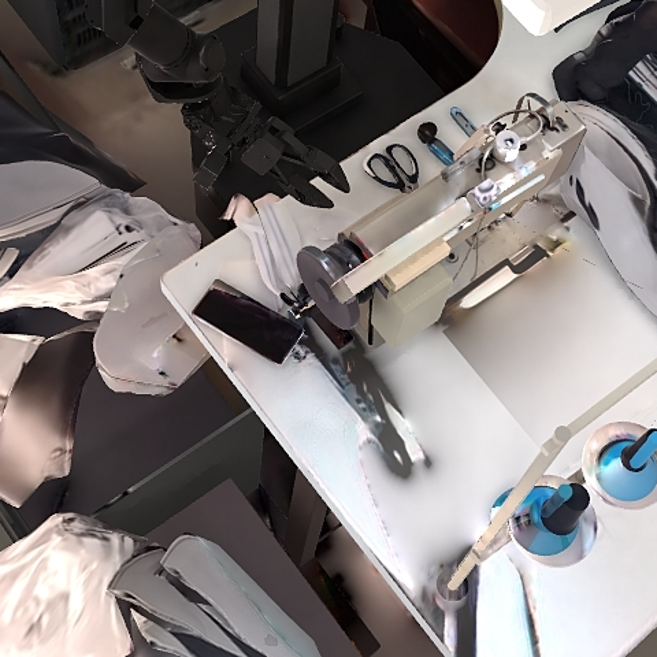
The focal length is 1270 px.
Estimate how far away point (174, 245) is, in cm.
222.5
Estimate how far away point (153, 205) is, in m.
2.301
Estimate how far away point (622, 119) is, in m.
2.230
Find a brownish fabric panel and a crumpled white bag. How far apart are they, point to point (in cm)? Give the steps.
Brownish fabric panel: pixel (28, 427), depth ≈ 211.6 cm
Crumpled white bag: pixel (65, 589), depth ≈ 197.9 cm
Offset in the image plane ≈ 25.5 cm
Depth offset = 211.6 - 197.9 = 13.7 cm
Straight-line distance = √(offset in the image plane² + depth offset²) = √(25.5² + 13.7²) = 28.9 cm
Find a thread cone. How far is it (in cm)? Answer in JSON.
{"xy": [533, 526], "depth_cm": 166.3}
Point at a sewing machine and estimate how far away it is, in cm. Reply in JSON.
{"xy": [412, 225], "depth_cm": 190.2}
